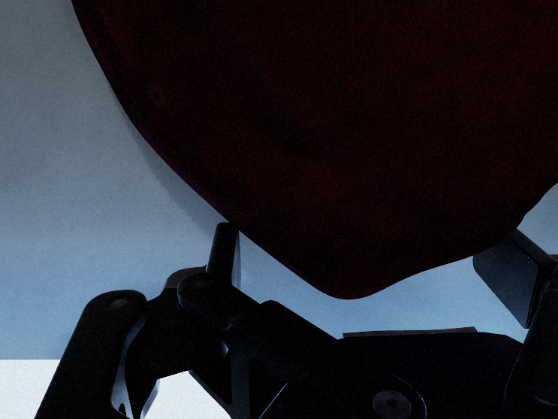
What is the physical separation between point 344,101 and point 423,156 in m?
0.021

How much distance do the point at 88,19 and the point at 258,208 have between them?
70mm

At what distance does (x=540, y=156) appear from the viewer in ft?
0.302

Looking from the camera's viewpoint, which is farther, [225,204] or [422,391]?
[225,204]

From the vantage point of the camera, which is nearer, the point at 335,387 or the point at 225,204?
the point at 335,387

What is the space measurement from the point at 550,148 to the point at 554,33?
22 mm

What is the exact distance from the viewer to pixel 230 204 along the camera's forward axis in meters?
0.133

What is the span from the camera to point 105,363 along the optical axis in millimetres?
88

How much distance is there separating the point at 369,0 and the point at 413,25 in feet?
0.033

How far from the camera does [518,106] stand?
0.092 metres

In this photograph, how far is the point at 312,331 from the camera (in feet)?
0.290

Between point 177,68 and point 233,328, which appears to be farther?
point 177,68

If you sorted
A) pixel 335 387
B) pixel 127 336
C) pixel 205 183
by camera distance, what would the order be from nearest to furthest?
pixel 335 387, pixel 127 336, pixel 205 183

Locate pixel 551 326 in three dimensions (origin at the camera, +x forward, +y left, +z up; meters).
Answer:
(0.087, -0.053, -0.023)

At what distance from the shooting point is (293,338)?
8.6 centimetres

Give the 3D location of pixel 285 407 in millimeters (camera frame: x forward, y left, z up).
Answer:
(78, -1, -34)

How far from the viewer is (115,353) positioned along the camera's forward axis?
0.091m

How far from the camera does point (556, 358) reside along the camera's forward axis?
0.079 meters

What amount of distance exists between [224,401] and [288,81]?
7.6 cm

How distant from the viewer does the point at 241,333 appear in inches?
3.60

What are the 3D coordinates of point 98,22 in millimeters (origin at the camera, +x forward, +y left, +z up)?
(119, 47, 49)

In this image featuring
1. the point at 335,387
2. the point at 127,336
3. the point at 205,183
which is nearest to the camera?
the point at 335,387

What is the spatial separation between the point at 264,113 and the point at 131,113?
4.7 cm
